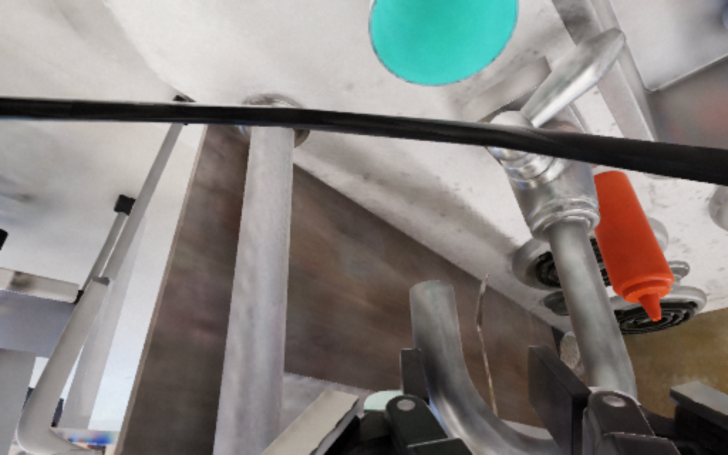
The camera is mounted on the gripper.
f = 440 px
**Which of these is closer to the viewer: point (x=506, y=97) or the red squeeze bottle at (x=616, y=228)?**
point (x=506, y=97)

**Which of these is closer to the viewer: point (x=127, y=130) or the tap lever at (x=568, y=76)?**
tap lever at (x=568, y=76)

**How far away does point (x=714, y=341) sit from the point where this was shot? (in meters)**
0.545

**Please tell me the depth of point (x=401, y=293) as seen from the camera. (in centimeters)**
33.9

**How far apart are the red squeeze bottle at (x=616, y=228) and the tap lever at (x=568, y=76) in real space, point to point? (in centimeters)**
13.5

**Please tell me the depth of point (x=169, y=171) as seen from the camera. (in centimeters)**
116.3

